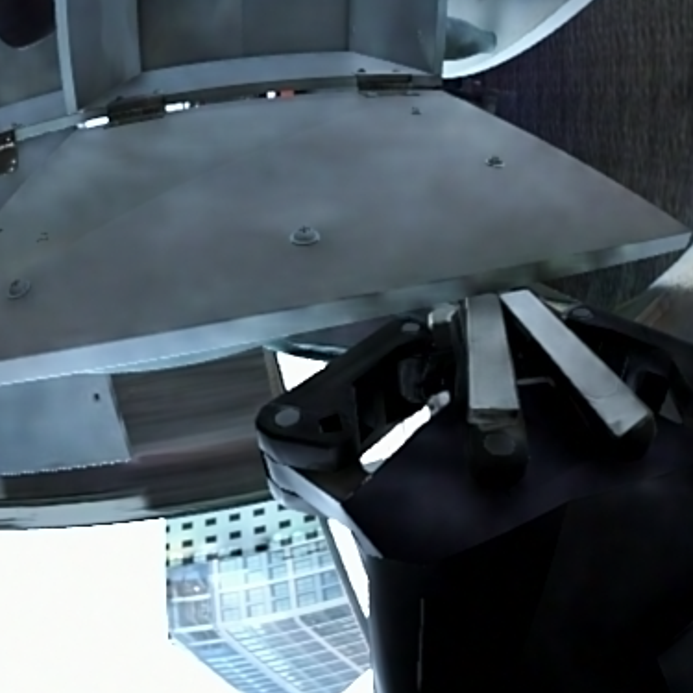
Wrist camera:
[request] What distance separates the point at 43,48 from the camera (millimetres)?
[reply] 380 mm.
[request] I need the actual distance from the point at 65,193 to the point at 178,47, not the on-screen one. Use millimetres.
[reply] 413 mm.
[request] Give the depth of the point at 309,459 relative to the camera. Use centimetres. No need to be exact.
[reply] 9 cm.
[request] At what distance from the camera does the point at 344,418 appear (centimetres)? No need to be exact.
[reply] 9 cm.
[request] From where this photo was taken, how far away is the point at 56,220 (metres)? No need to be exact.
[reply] 0.15 m.
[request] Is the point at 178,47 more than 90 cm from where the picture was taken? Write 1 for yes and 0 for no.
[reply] 0
